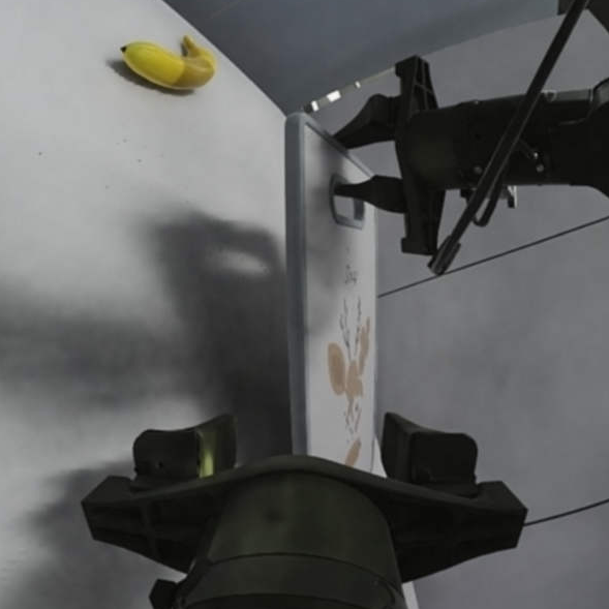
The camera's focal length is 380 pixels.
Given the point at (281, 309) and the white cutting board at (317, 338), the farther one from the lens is the point at (281, 309).
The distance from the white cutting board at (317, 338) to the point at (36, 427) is 179 millimeters.
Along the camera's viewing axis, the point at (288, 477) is 94 millimeters out.
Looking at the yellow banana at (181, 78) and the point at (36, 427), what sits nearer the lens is the point at (36, 427).
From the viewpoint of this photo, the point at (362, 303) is 369 millimeters away.
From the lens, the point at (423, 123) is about 213 millimeters away.
